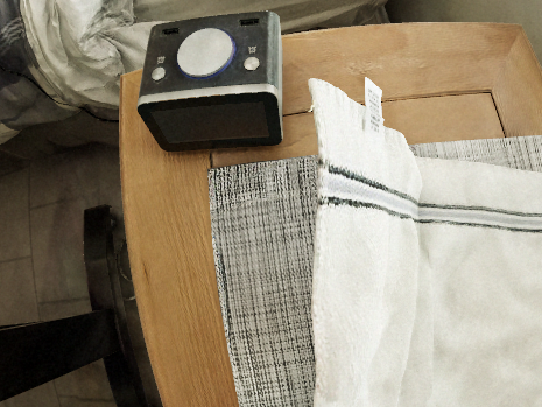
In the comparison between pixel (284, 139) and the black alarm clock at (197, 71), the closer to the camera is the black alarm clock at (197, 71).
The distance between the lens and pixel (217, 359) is 0.254 meters.
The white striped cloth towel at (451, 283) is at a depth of 0.242 meters.
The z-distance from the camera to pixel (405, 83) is 0.275 meters.
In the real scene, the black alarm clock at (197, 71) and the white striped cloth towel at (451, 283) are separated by 0.241 meters, point to point.
